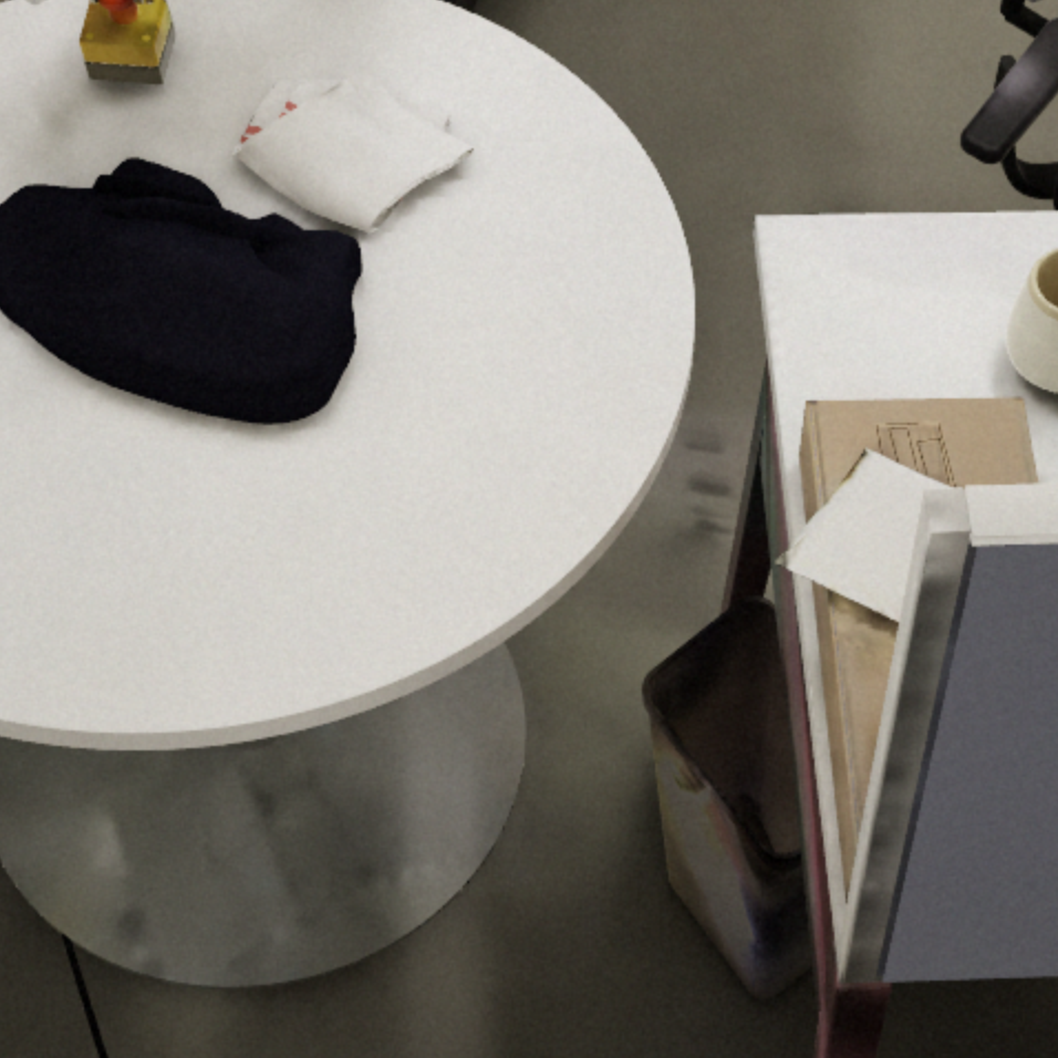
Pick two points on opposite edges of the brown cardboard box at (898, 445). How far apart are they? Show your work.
Real size: about 19.1 cm
Edges: (799, 463), (1026, 424)
Apparent size = sqrt((1026 - 799)^2 + (463 - 424)^2) = 230 px
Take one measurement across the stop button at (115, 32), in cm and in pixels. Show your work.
Real size: about 8.7 cm
Edges: (84, 24), (172, 47)
Apparent size = sqrt((172 - 84)^2 + (47 - 24)^2) = 91 px
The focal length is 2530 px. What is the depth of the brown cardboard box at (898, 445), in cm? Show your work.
Distance = focal length * real size / apparent size = 2530 * 19.1 / 230 = 210.1 cm
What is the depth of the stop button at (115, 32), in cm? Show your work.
Distance = focal length * real size / apparent size = 2530 * 8.7 / 91 = 241.9 cm
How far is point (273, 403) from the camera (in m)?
2.159
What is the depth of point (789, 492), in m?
2.144
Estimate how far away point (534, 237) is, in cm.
233.7
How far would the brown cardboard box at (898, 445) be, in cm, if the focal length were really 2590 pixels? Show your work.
Distance = focal length * real size / apparent size = 2590 * 19.1 / 230 = 215.1 cm
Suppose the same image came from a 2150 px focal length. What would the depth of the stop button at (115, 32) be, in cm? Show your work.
Distance = focal length * real size / apparent size = 2150 * 8.7 / 91 = 205.5 cm
